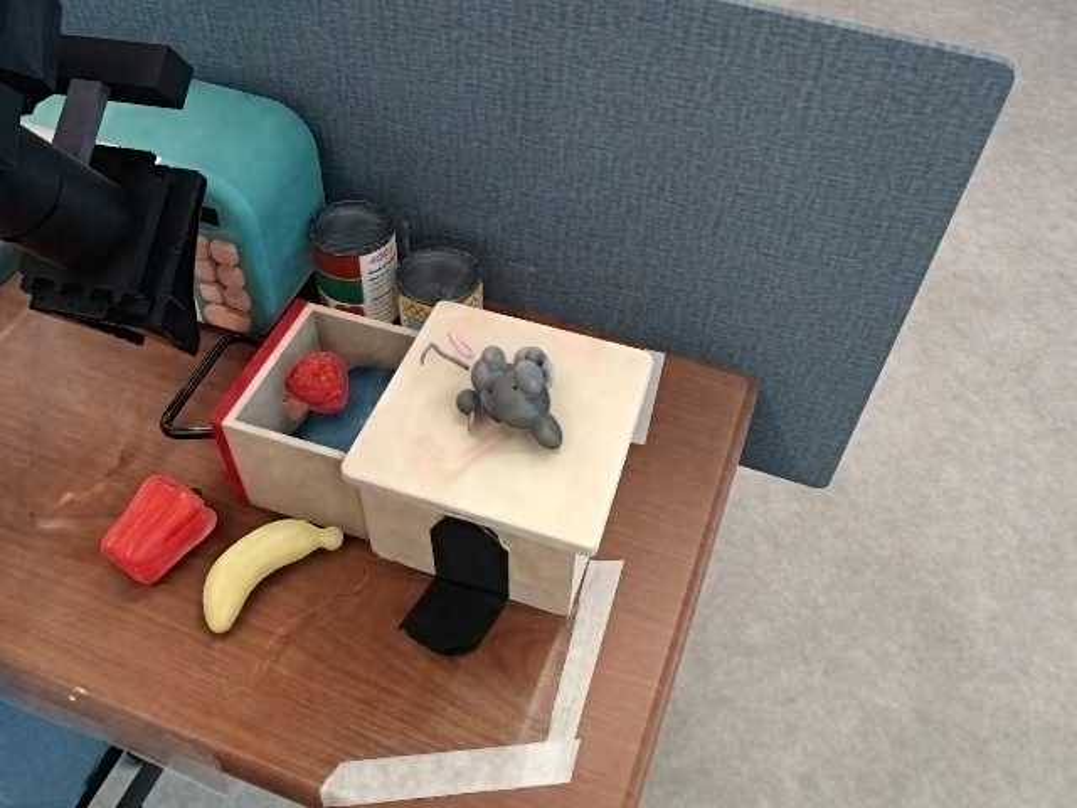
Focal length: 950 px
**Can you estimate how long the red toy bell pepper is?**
6.7 cm.

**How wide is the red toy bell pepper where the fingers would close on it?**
4.7 cm.

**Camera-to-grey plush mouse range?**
53.6 cm.

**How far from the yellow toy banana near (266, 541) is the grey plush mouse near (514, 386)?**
19.2 cm.

